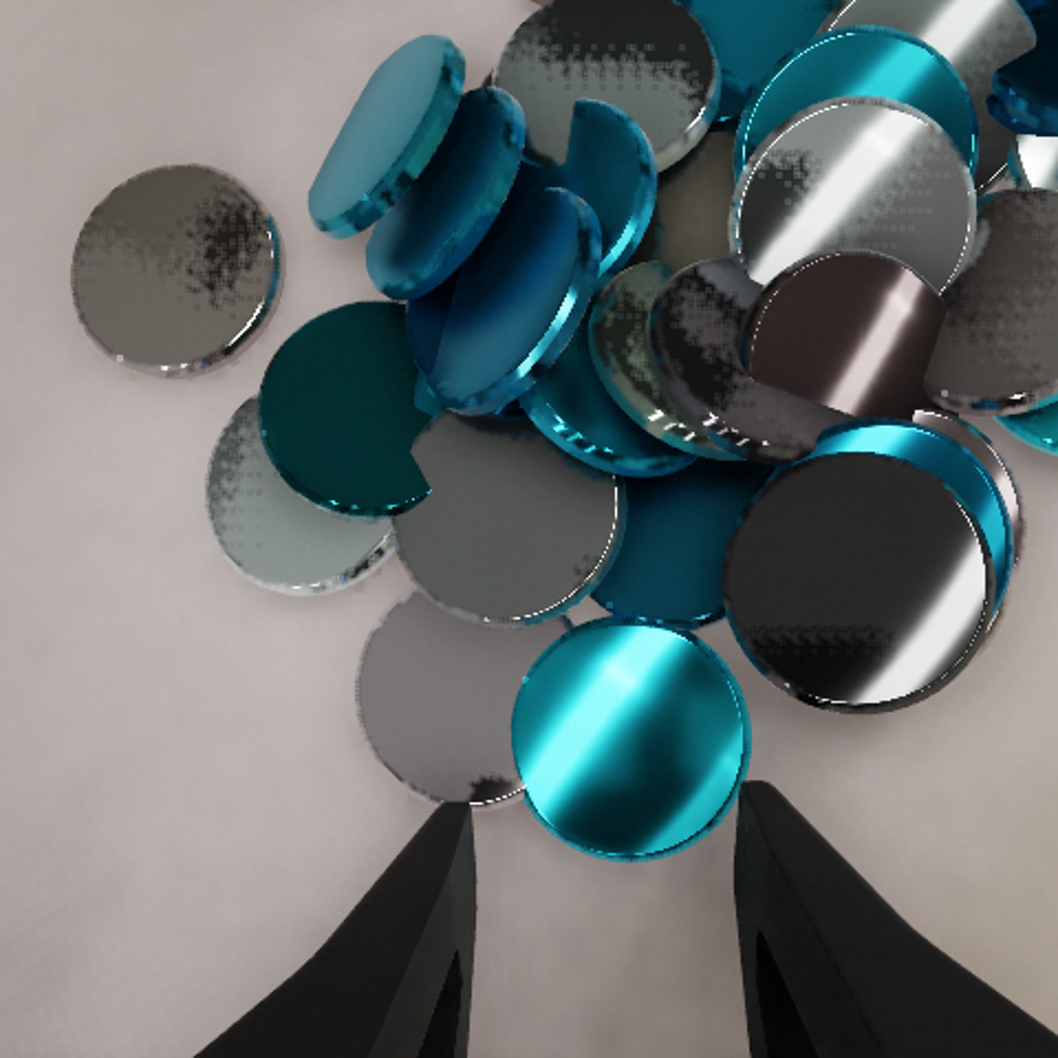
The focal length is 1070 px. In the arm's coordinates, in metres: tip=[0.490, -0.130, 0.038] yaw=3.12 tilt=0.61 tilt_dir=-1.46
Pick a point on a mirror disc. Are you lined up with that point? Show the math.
Mirror disc: at (620, 743)
Spot straight below the gripper: (607, 833)
Offset right in the image ~ 0.002 m
Offset up in the image ~ 0.010 m
Image right, in the arm's axes = (cos(yaw), sin(yaw)) = (cos(3.12), sin(3.12)) = (-1.000, 0.022)
Image up, in the arm's axes = (-sin(yaw), cos(yaw)) = (-0.022, -1.000)
Move = offset right * image right + offset up * image up = 0.002 * (-1.000, 0.022) + 0.010 * (-0.022, -1.000) = (-0.002, -0.010) m
Target = tip + move = (0.490, -0.130) + (-0.002, -0.010) = (0.488, -0.140) m
Distance to move = sqrt((-0.002)**2 + (-0.010)**2) = 0.010 m
Lined up (within 0.02 m)? 0.010 < 0.02, so yes
